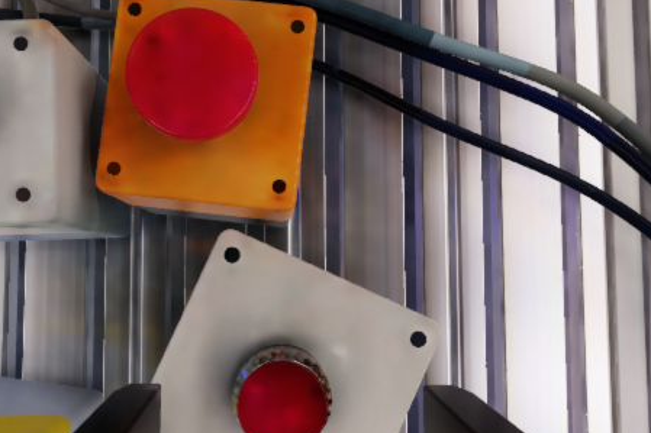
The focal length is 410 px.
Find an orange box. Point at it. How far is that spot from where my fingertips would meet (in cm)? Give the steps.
Where the fingertips would meet: pixel (289, 424), depth ≈ 9.1 cm
Orange box: pixel (193, 131), depth ≈ 12.1 cm
Ahead = object depth - fingertip depth = 12.1 - 9.1 = 3.0 cm
Right of the fingertips ≈ -2.7 cm
Down from the fingertips ≈ -7.2 cm
Total distance = √(ahead² + right² + down²) = √(3.0² + (-2.7)² + (-7.2)²) = 8.3 cm
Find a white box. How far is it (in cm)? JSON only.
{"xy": [290, 352], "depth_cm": 11.3}
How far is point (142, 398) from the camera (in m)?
0.08
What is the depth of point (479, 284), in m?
0.21
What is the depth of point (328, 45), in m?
0.22
